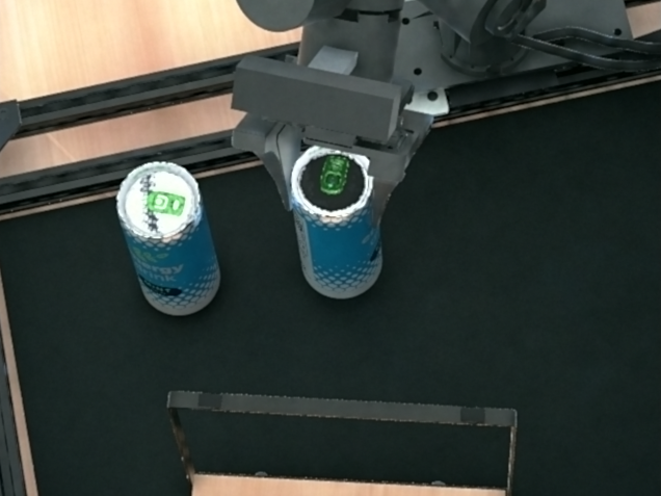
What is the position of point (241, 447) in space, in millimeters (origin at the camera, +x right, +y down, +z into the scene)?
(-58, 130, 1538)

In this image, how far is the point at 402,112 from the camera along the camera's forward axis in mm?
1439

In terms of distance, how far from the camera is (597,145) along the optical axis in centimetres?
161.0

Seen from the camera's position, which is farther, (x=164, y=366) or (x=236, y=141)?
(x=164, y=366)

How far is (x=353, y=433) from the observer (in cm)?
153.8

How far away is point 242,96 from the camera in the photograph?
130.7 cm

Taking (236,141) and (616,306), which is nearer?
(236,141)

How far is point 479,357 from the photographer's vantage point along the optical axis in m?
1.55

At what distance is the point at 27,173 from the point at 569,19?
386mm

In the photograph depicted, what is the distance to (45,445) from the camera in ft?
5.07

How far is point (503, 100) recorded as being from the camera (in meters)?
1.61

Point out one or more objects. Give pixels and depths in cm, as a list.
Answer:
- wooden shelf (281, 487): 148.1 cm

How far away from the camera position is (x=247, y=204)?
1.60 metres

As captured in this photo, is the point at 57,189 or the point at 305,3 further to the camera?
the point at 57,189

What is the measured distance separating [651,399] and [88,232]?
0.40 m

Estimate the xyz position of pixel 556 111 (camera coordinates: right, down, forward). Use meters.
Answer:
(0.156, -0.094, 1.621)

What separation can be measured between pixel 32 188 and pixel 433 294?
0.927 feet

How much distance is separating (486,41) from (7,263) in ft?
1.17
